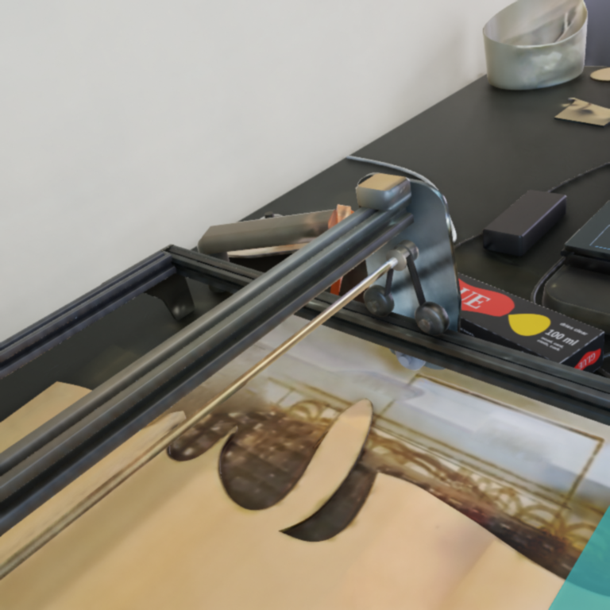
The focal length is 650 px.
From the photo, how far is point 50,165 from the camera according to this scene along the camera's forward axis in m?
0.69

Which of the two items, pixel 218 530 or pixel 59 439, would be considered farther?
pixel 218 530

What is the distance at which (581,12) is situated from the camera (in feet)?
3.67

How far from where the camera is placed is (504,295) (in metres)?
0.55

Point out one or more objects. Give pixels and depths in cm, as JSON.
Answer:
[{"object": "laser cutter", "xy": [402, 268], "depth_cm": 43.0}, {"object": "dark grey charger", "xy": [522, 224], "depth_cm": 67.2}, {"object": "tan flat scrap", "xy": [585, 110], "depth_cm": 97.5}]

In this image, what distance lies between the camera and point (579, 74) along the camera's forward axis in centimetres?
111.8

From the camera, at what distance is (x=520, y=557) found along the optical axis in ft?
1.19

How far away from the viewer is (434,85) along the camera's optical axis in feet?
3.83

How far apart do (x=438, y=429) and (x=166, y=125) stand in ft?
1.69

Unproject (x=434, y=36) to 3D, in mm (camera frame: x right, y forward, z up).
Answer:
(225, 1130, 469)

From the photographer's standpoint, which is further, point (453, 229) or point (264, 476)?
point (453, 229)

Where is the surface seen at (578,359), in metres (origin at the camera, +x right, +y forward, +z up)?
(0.201, 0.476, -0.040)

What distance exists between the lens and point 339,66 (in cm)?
97.5

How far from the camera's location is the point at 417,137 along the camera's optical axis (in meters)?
1.02

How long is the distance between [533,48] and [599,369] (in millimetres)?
754

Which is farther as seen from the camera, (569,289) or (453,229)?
(453,229)

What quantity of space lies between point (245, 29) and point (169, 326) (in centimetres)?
41.1

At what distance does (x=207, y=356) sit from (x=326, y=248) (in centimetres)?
9.7
